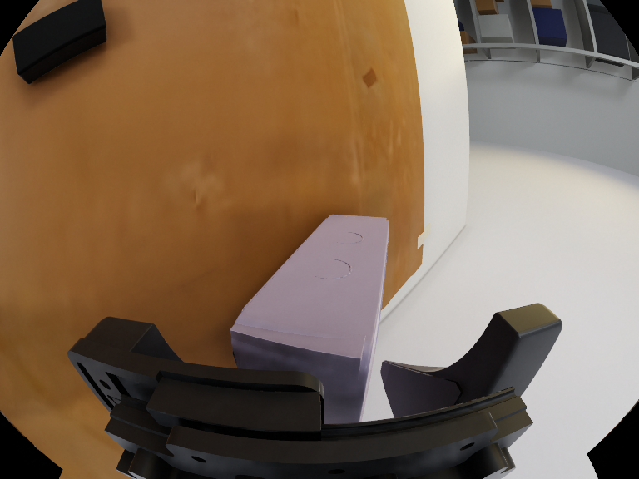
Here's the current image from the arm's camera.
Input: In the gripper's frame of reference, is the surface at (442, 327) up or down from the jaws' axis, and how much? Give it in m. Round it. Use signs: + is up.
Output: -0.10
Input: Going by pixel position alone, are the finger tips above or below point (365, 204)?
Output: Below
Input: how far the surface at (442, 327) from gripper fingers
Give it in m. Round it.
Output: 0.25
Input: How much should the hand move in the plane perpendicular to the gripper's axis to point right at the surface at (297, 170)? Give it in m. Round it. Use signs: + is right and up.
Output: -0.02, +0.11
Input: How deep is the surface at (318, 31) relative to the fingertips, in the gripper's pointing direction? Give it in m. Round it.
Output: 0.10
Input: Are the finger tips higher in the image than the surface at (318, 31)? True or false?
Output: False
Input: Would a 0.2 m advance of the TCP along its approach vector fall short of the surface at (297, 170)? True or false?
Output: False
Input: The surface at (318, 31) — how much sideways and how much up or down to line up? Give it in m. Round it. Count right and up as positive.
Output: +0.00, +0.23
